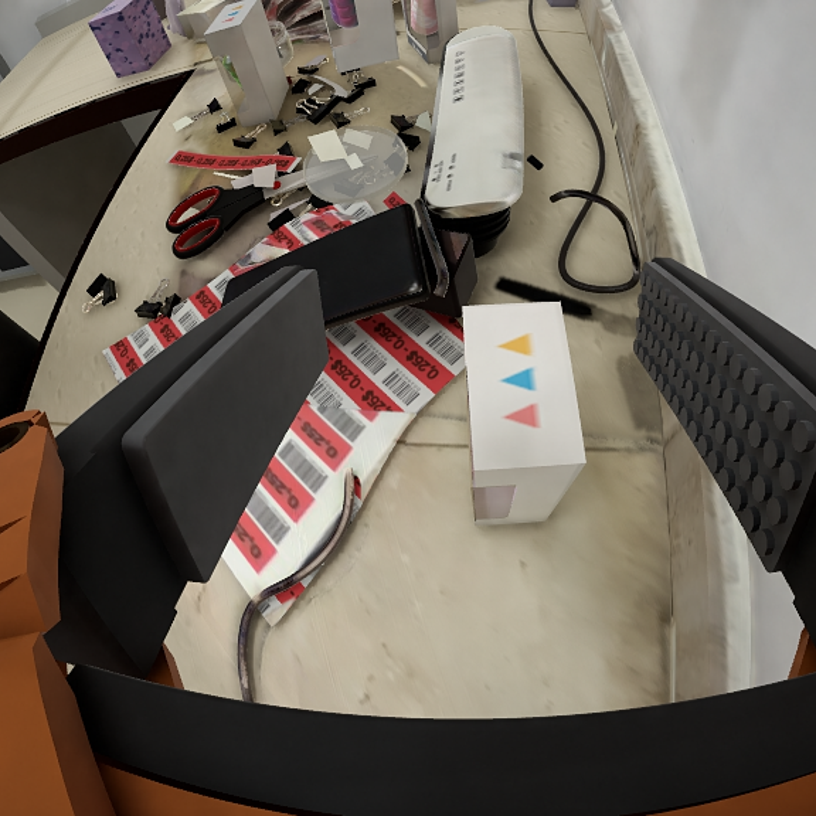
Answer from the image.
hmm, the toy box @ (522, 442)... left of my hand or right?
Options: right | left
right
Relative to the gripper, is the translucent lid @ (369, 146) on the left?
Options: Yes | No
Yes
Which gripper-frame move puts the fingers right at the spot at pixel (452, 87)?
Options: left: 0.022 meters, down: 0.092 meters, forward: 0.426 meters | left: 0.022 meters, up: 0.092 meters, forward: 0.426 meters | right: 0.022 meters, down: 0.092 meters, forward: 0.426 meters | right: 0.022 meters, up: 0.092 meters, forward: 0.426 meters
left: 0.022 meters, up: 0.092 meters, forward: 0.426 meters
Under 0.2 meters from my fingertips to the spot at pixel (278, 693)?
Options: No | Yes
No
How much does the wrist need to advance for the fingertips to be even with the toy box @ (522, 442)?
Options: 0.040 meters | 0.022 meters | 0.073 meters
0.073 meters
